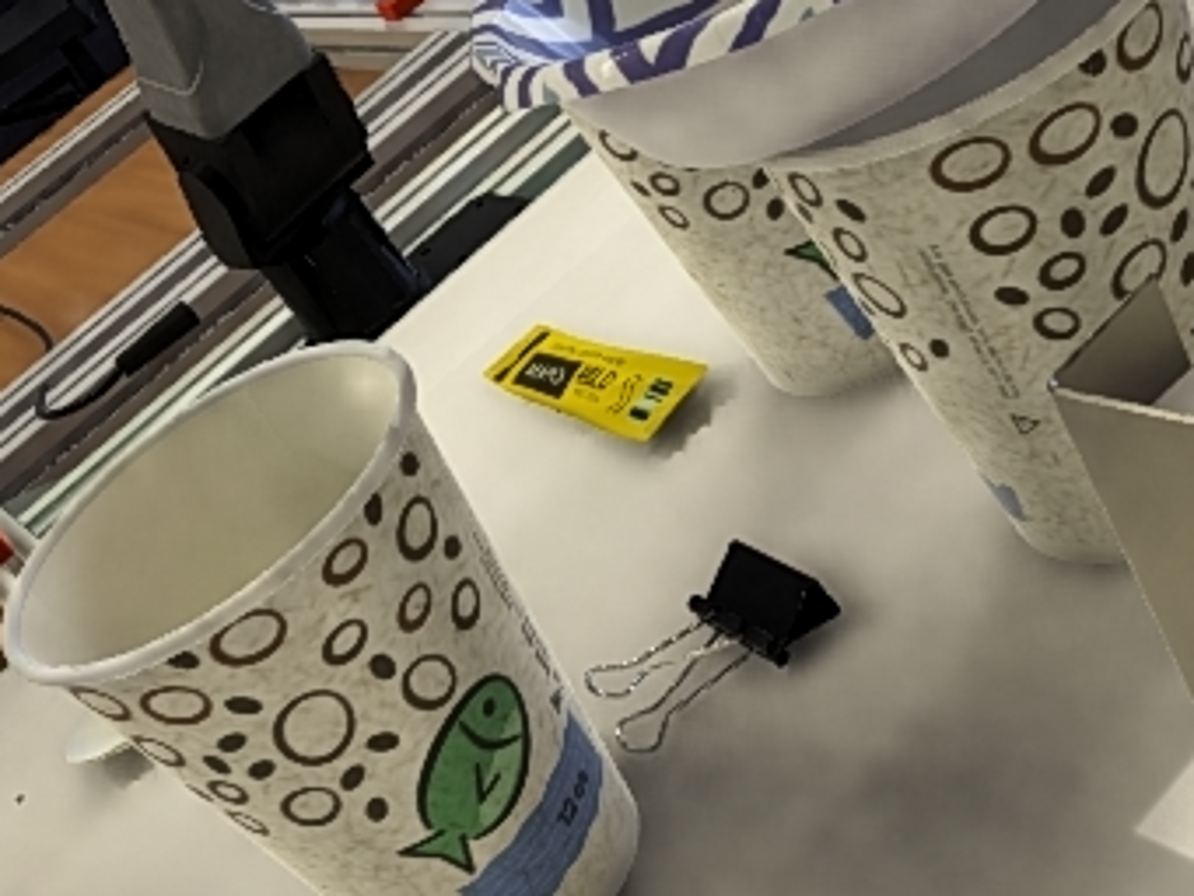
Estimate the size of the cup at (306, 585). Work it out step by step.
Physical span ≈ 13.0 cm
Opposite edges: (126, 451), (636, 833)
Apparent span = sqrt((636 - 126)^2 + (833 - 451)^2) = 637 px
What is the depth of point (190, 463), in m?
0.362
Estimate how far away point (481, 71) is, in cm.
32.3
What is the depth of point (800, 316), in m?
0.445
